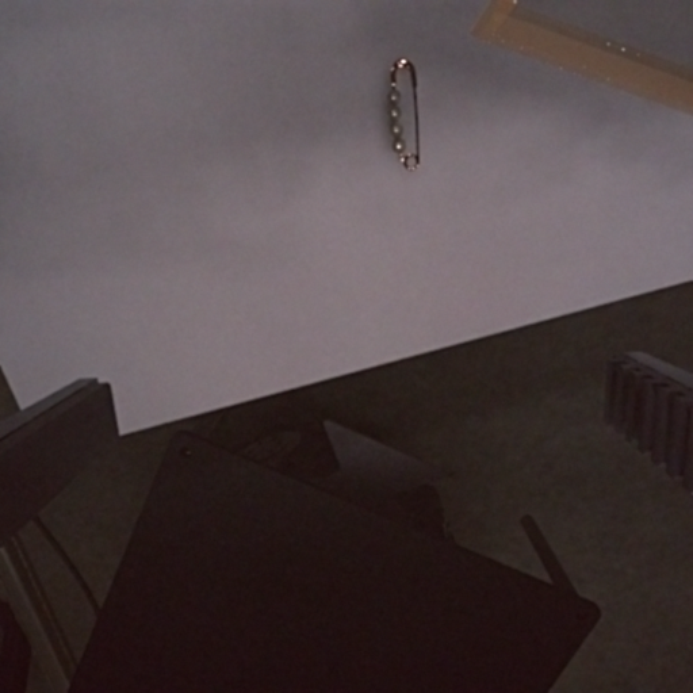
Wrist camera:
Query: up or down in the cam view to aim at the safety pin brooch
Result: up
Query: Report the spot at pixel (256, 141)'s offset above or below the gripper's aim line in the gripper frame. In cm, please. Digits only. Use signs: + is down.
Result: -6.1
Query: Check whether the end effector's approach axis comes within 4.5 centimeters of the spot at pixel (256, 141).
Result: No
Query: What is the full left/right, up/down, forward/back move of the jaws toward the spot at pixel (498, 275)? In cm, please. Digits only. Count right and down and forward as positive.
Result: (+5.8, -1.0, +12.0)
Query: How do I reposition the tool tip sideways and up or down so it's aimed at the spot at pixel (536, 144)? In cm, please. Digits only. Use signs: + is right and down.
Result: (+6.9, -6.0)
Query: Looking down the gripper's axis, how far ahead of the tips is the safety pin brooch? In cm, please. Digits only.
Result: 11.5
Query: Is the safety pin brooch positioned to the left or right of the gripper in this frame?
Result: right
